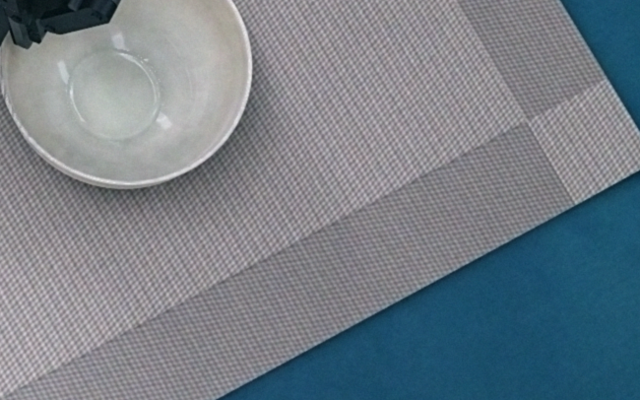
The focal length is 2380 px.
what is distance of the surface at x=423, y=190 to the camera It's 46.0 inches away.
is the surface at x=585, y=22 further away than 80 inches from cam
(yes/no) no
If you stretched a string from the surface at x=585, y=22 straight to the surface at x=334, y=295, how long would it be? Around 7.7 inches.
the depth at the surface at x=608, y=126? Approximately 46.8 inches.
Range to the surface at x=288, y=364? I'd say 44.9 inches.
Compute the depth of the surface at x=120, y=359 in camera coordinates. The surface at x=120, y=359 sits about 44.3 inches away.
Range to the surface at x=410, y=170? It's 46.1 inches away.
